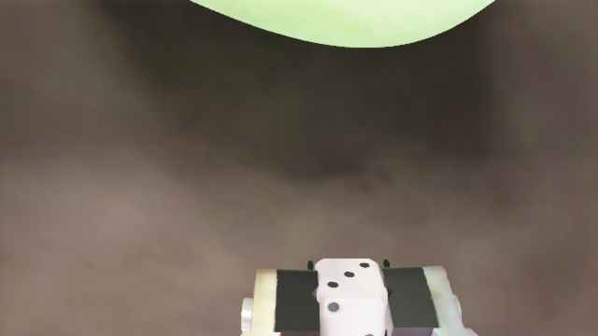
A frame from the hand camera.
Looking at this photo, what's the depth of the spot at pixel column 396, row 291 (centimetres)? Number only. 9.1
Using depth, how far is the spot at pixel column 294, row 18 from the spot at pixel column 396, row 291 (centimetres)? Number only. 6.4
Depth reading at the spot at pixel column 294, row 18 (centimetres)? Number only. 5.4
